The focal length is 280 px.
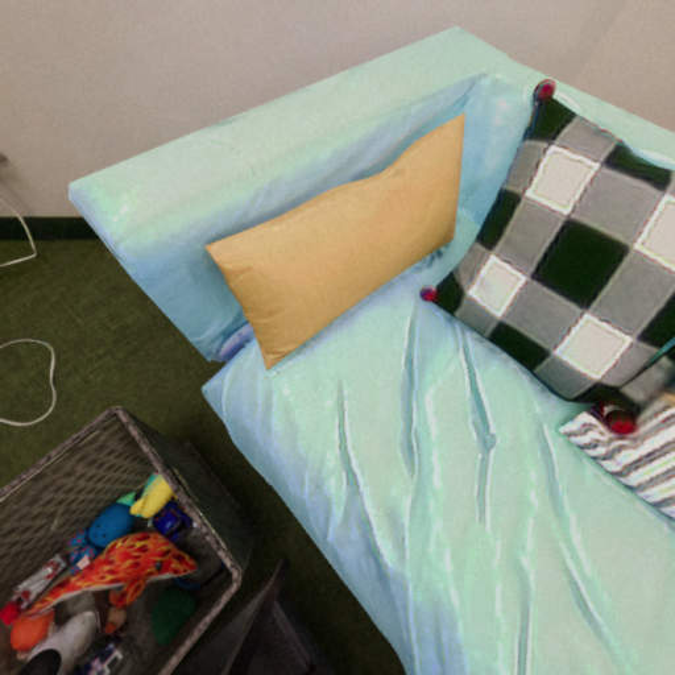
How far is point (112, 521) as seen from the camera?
64.9 cm

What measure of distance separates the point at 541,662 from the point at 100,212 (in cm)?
76.1

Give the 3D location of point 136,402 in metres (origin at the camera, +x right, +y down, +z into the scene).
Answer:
(-0.619, 0.201, 0.867)

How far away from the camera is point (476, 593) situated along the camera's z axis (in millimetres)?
379

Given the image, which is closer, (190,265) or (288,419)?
(190,265)

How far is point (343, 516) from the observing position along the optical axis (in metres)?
0.40

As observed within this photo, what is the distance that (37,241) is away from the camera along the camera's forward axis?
110.5 cm

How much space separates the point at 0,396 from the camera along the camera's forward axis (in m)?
0.85

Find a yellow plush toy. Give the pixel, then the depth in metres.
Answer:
(148, 506), 0.673 metres

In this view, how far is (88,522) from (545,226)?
1.15 metres

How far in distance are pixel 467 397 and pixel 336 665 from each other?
0.70m

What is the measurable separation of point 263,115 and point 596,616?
848mm

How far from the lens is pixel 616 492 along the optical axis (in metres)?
0.45

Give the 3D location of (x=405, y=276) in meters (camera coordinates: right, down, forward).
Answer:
(0.148, -0.133, 0.613)

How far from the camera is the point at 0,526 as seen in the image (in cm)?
49.9

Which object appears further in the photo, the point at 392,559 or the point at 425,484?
the point at 425,484

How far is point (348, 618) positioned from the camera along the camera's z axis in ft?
2.24

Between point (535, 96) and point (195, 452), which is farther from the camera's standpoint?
point (195, 452)

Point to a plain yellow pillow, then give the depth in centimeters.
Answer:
(396, 231), 46.9 centimeters

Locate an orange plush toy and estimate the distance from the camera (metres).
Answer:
(136, 560), 0.605 metres
